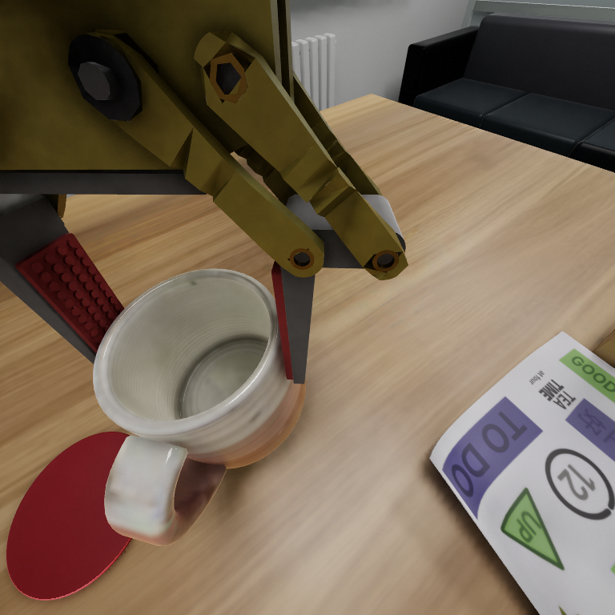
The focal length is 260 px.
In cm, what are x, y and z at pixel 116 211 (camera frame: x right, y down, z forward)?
(-28.1, -14.2, 37.9)

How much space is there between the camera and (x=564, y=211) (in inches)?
12.71

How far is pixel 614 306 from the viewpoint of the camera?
24.1 cm

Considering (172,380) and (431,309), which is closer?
(172,380)

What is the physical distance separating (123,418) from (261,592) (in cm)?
14.4

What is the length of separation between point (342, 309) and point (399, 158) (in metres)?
0.32

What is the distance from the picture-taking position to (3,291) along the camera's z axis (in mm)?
296

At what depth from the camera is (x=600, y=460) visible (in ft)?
0.56

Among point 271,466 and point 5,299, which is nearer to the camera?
point 271,466

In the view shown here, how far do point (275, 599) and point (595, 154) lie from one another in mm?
1980

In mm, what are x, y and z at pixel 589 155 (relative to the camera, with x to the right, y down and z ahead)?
(1365, -734, 1248)

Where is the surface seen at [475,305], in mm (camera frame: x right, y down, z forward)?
(163, -2, 250)

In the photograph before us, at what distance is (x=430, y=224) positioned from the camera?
0.32 metres

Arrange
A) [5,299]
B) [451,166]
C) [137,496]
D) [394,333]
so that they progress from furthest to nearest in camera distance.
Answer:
[451,166] → [5,299] → [394,333] → [137,496]

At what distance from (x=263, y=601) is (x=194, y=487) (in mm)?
93

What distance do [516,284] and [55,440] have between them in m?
0.43

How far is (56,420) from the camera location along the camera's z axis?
209mm

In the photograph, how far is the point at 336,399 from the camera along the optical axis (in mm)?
206

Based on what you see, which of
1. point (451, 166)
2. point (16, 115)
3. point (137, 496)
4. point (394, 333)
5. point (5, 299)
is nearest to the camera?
point (16, 115)

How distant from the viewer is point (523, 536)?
152mm

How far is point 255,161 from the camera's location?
0.244ft

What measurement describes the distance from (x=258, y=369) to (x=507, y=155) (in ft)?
1.74
